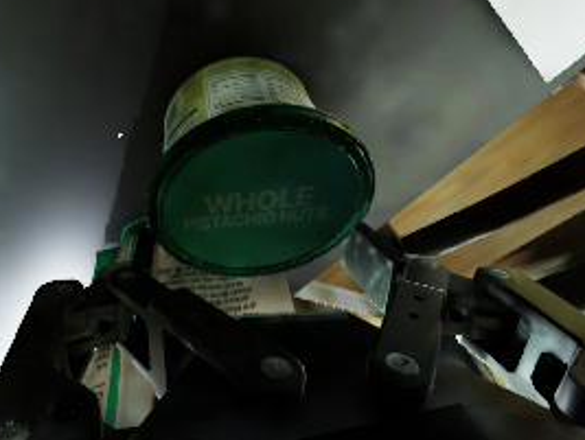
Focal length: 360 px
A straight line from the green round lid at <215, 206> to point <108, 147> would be 10 centimetres long.
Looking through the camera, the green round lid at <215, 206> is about 14 centimetres away.
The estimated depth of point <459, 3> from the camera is 19 centimetres.
